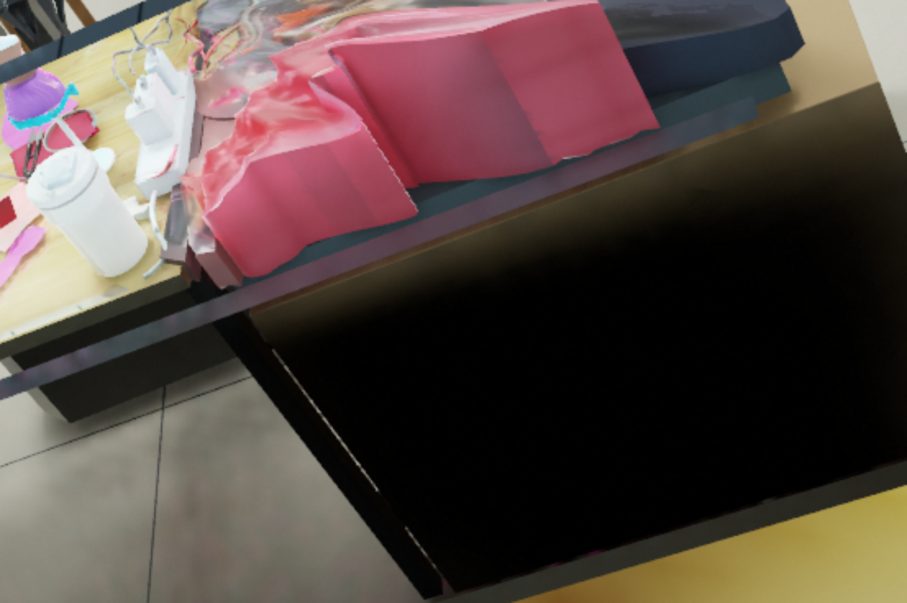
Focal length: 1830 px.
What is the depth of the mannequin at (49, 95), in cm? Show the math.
Real span ≈ 6.9 cm
Edges: (41, 126), (55, 75)
Span in pixels = √((55 - 41)² + (126 - 75)²) = 53 px
Distance from the camera = focal length × real span / span in pixels = 1830 × 6.9 / 53 = 238.2 cm
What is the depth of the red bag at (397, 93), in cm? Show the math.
Real span ≈ 21.4 cm
Edges: (368, 13), (430, 181)
Span in pixels = √((430 - 368)² + (181 - 13)²) = 179 px
Distance from the camera = focal length × real span / span in pixels = 1830 × 21.4 / 179 = 218.8 cm
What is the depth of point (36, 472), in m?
3.332
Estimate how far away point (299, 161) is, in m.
2.149
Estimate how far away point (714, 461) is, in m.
2.470
